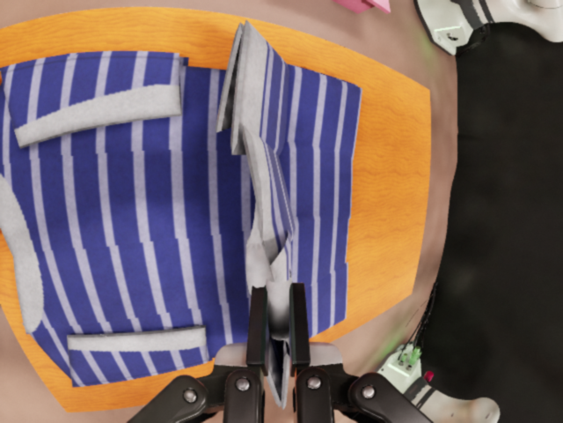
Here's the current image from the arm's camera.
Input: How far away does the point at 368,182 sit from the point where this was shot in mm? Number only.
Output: 269
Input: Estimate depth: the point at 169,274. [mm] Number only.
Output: 169
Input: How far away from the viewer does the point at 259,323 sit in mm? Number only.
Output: 88
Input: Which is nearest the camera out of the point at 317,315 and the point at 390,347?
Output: point at 317,315
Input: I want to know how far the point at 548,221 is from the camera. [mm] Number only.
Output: 360
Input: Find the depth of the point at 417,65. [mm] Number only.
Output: 427
